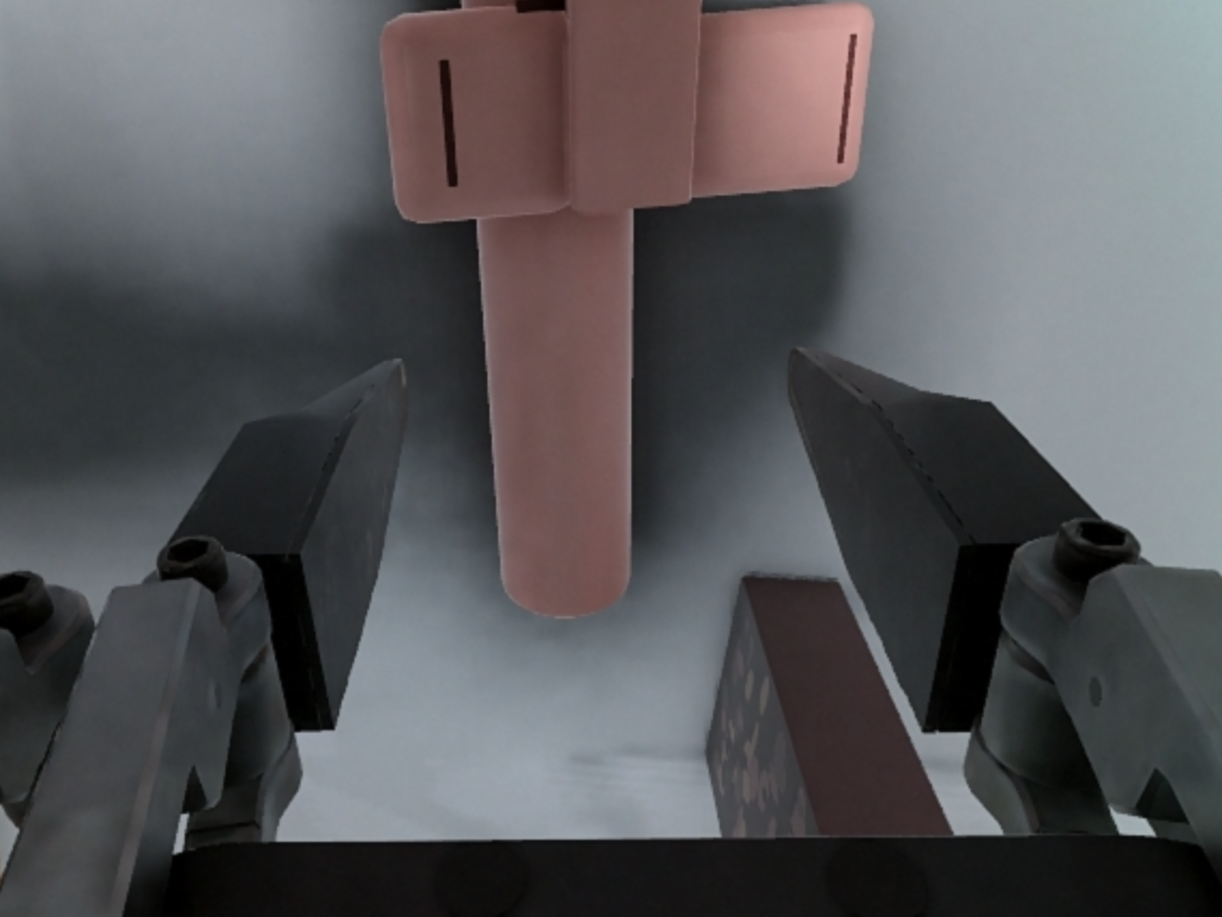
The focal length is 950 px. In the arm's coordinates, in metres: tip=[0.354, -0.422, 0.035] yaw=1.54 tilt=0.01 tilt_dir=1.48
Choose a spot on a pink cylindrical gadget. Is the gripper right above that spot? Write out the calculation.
Pink cylindrical gadget: at (604, 106)
Where the gripper would land: (587, 307)
Error right in the image ≈ 0.002 m
Error up in the image ≈ 0.033 m
Image right, in the arm's axes = (cos(yaw), sin(yaw)) = (cos(1.54), sin(1.54)) = (0.031, 1.000)
Image up, in the arm's axes = (-sin(yaw), cos(yaw)) = (-1.000, 0.031)
Move = error right × image right + error up × image up = 0.002 × (0.031, 1.000) + 0.033 × (-1.000, 0.031) = (-0.033, 0.003) m
Goal = tip + move = (0.354, -0.422) + (-0.033, 0.003) = (0.321, -0.419) m
Length of the move = √((-0.033)² + 0.003²) = 0.033 m
Lined up (within 0.02 m)? 0.033 ≥ 0.02, so no
